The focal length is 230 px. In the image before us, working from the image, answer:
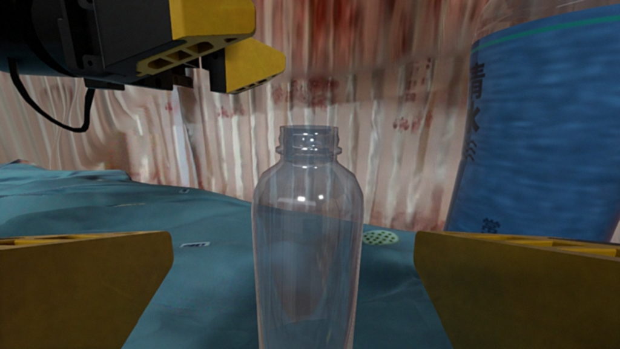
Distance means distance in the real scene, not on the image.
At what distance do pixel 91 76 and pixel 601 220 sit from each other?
25.9 centimetres

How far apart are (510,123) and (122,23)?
0.629 feet

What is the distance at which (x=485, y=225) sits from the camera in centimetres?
13.7

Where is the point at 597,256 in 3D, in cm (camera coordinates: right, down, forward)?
(4.4, 1.3, 3.5)

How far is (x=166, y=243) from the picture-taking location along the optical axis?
8.5 centimetres

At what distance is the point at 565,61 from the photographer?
10.2 centimetres

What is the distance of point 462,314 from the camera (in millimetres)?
62

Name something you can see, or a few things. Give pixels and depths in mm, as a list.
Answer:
- small clear plastic bottle [304, 209]: 81 mm

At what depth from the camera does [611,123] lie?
10.2 cm

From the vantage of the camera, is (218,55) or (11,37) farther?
(218,55)

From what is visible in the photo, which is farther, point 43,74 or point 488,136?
point 43,74

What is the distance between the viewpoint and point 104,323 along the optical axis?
2.40 inches

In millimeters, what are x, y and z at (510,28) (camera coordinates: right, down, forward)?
(101, -73, 114)

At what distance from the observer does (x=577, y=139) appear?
10.7 cm

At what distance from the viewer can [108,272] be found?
0.202 feet

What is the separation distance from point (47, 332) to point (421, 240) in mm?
103

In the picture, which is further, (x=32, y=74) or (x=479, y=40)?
(x=32, y=74)

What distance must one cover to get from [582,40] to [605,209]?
0.269 ft
